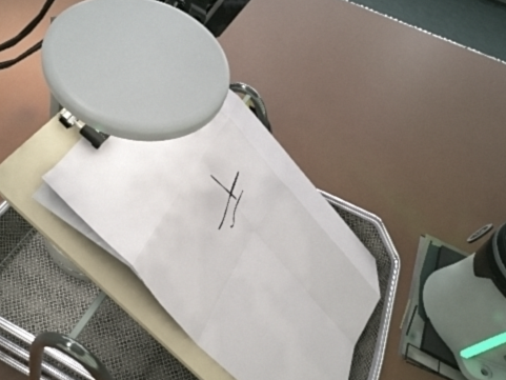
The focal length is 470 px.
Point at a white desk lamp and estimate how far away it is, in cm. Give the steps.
Location: (176, 91)
Edges: (42, 45), (228, 91)
Size in pixels = sqrt((228 - 42)^2 + (91 - 45)^2) = 192 px
True size: about 11.2 cm
Distance from the camera = focal length * true size / size in pixels = 470 * 11.2 / 192 = 27.4 cm
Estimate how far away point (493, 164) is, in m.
0.82
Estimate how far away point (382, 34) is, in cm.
101.1
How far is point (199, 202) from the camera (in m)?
0.34
